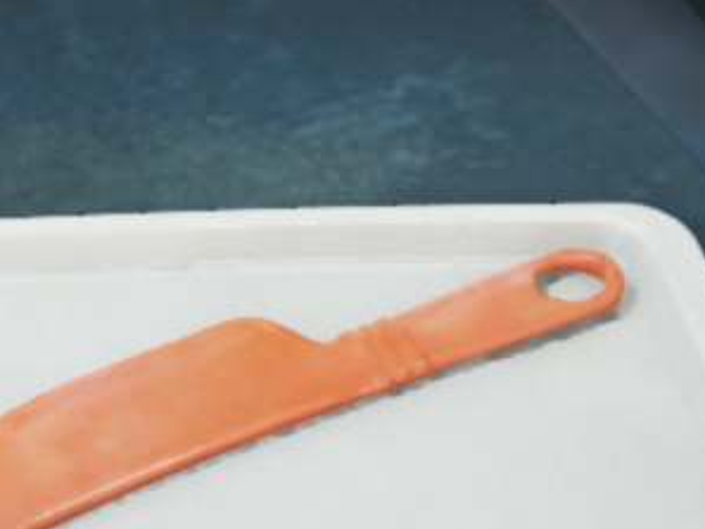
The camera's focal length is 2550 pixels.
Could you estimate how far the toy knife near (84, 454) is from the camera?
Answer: 0.607 m
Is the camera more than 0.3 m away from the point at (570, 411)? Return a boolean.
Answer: true
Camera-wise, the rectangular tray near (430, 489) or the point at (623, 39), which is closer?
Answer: the rectangular tray near (430, 489)
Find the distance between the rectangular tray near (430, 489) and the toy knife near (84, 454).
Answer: 0.083 m
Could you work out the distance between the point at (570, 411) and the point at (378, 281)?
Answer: 0.066 m
